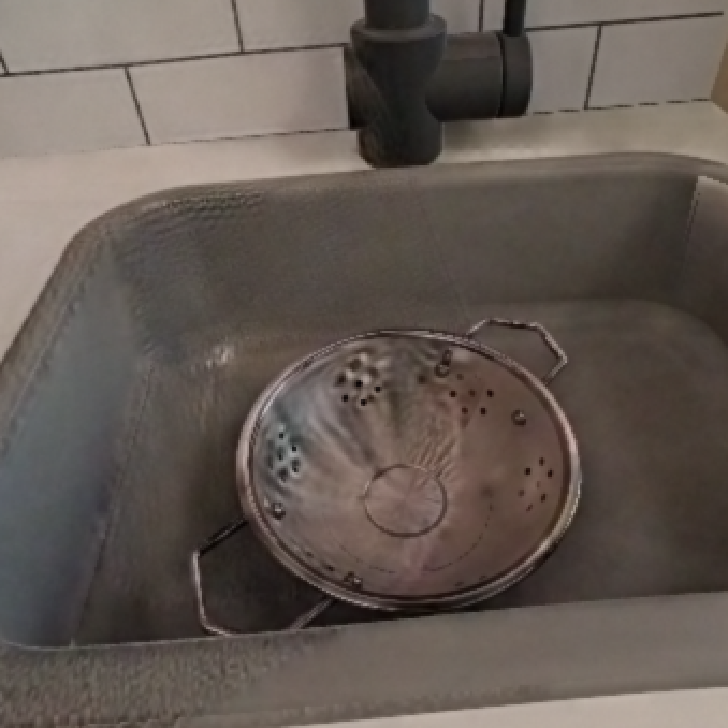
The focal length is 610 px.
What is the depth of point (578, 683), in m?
0.098
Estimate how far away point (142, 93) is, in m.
0.263
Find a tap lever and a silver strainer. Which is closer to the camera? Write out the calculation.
Tap lever: pixel (507, 39), depth: about 22.0 cm
Silver strainer: pixel (400, 503), depth: about 20.0 cm
Comparison: 20.0 < 22.0
Closer: silver strainer
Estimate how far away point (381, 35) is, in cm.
21.0
